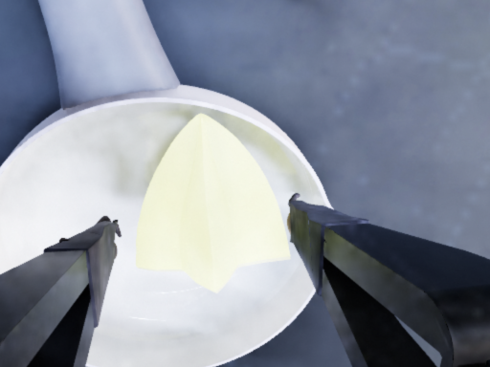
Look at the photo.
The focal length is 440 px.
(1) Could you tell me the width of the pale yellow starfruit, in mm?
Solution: 46
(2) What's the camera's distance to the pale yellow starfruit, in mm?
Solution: 137
